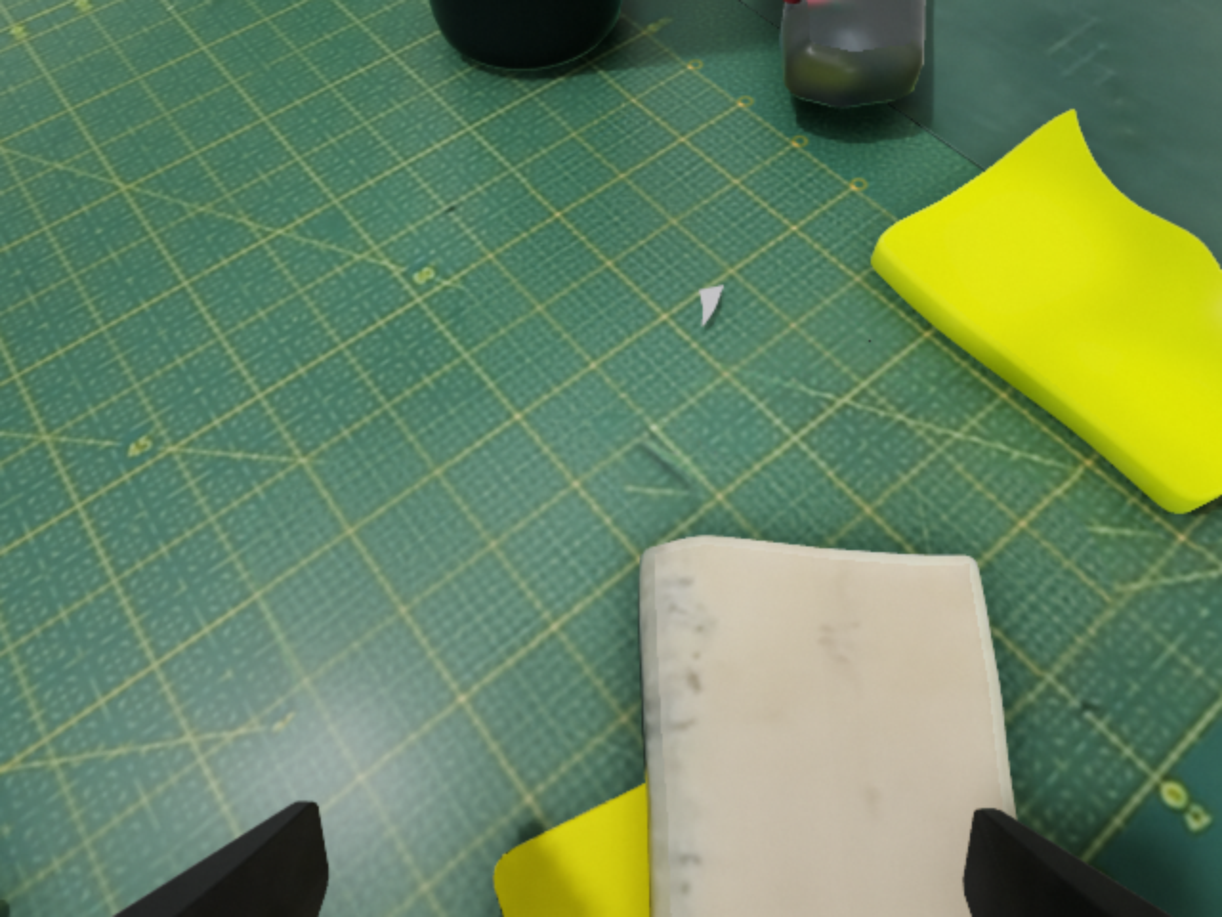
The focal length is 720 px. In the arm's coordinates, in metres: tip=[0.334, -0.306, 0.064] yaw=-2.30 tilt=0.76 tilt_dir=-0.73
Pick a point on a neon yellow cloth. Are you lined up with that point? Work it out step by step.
Neon yellow cloth: at (1089, 283)
Where the gripper would land if lowered straight down: (640, 833)
Offset right in the image ≈ 0.121 m
Offset up in the image ≈ 0.133 m
Image right, in the arm's axes = (cos(yaw), sin(yaw)) = (cos(-2.30), sin(-2.30)) = (-0.666, -0.746)
Image up, in the arm's axes = (-sin(yaw), cos(yaw)) = (0.746, -0.666)
Move = offset right × image right + offset up × image up = 0.121 × (-0.666, -0.746) + 0.133 × (0.746, -0.666) = (0.019, -0.179) m
Goal = tip + move = (0.334, -0.306) + (0.019, -0.179) = (0.353, -0.485) m
Length of the move = √(0.019² + (-0.179)²) = 0.180 m
Lined up (within 0.02 m)? 0.180 ≥ 0.02, so no
